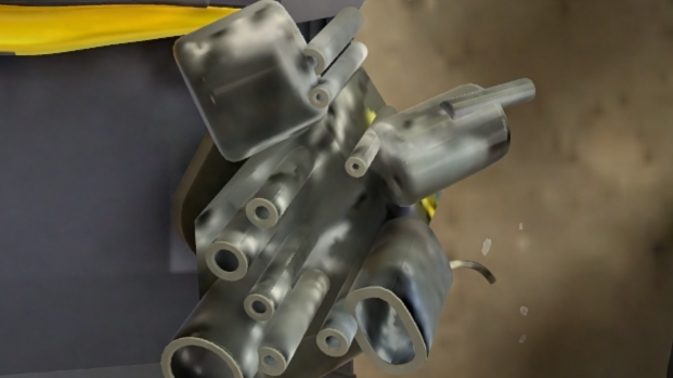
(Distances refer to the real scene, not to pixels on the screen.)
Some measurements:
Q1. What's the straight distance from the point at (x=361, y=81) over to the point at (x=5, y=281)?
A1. About 97 millimeters

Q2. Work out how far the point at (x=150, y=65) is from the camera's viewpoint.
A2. About 211 millimeters

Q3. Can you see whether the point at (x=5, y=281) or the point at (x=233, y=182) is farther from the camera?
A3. The point at (x=5, y=281)

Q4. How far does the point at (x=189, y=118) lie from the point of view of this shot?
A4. About 214 millimeters

